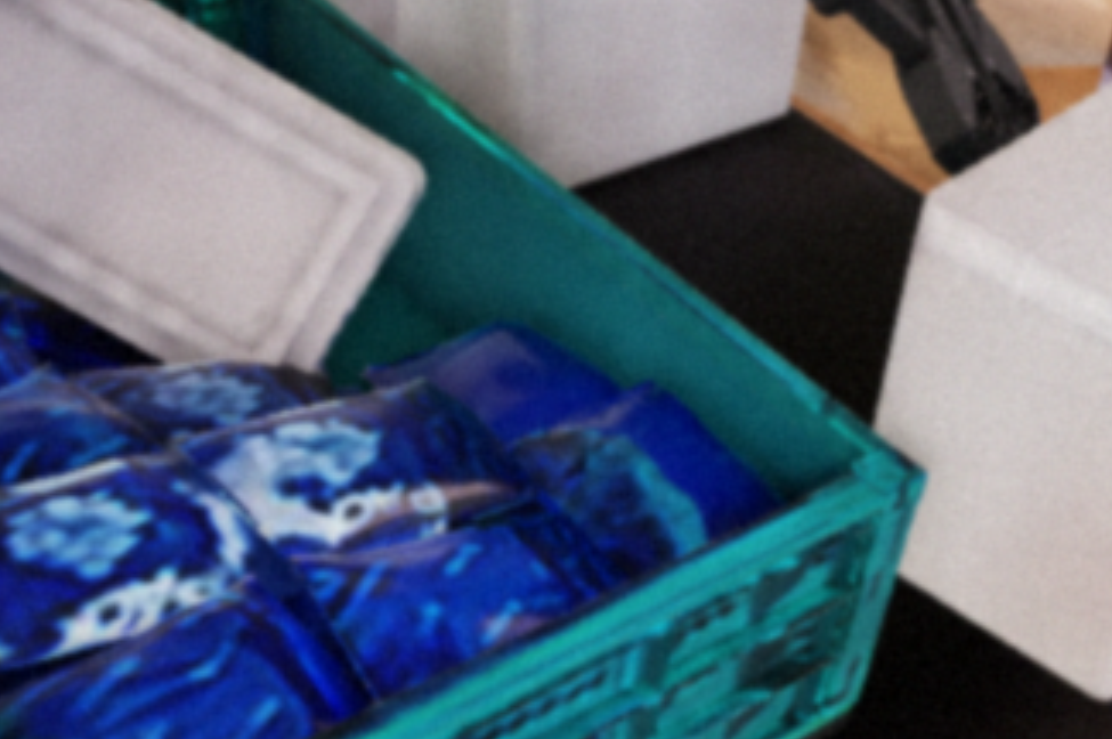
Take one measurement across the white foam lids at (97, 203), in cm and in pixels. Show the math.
Real span ≈ 15.8 cm
Edges: (46, 294), (191, 38)
Span in pixels = sqrt((191 - 46)^2 + (294 - 38)^2) = 294 px
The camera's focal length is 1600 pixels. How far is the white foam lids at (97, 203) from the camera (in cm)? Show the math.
Distance from the camera = focal length * real span / span in pixels = 1600 * 15.8 / 294 = 86.0 cm
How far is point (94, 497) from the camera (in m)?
0.686
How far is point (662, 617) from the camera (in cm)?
62.3
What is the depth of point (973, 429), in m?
0.702
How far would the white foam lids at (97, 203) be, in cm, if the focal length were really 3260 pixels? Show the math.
Distance from the camera = focal length * real span / span in pixels = 3260 * 15.8 / 294 = 175.2 cm
